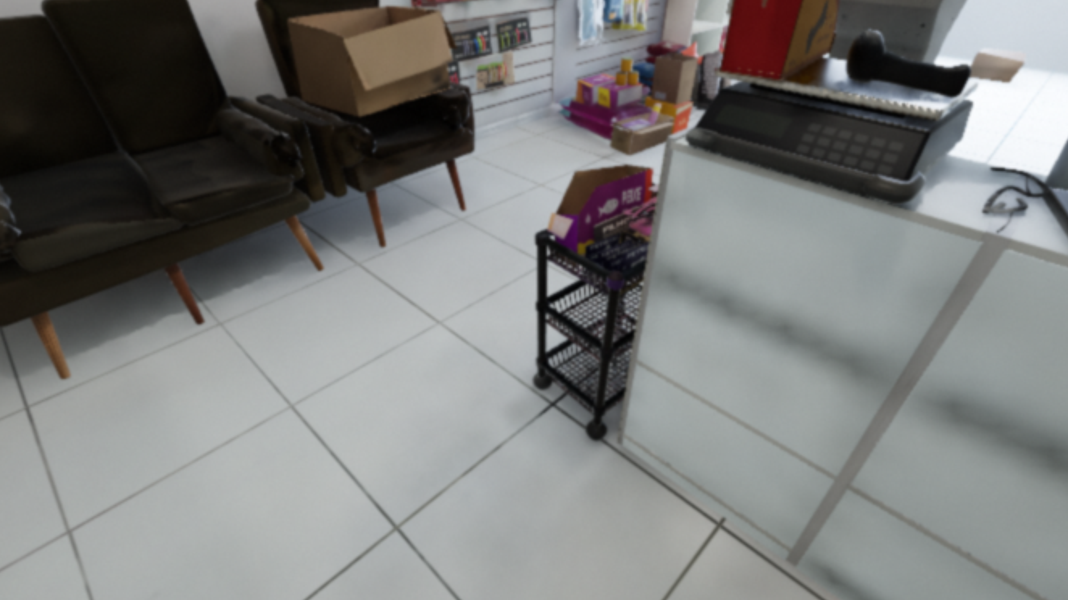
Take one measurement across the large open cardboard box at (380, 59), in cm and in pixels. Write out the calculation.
Physical size ≈ 62.3 cm
Edges: (296, 70), (449, 51)
Apparent size = √((449 − 296)² + (70 − 51)²) = 154 px
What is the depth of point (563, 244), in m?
1.305
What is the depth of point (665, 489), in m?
1.369
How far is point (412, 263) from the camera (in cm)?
222.4
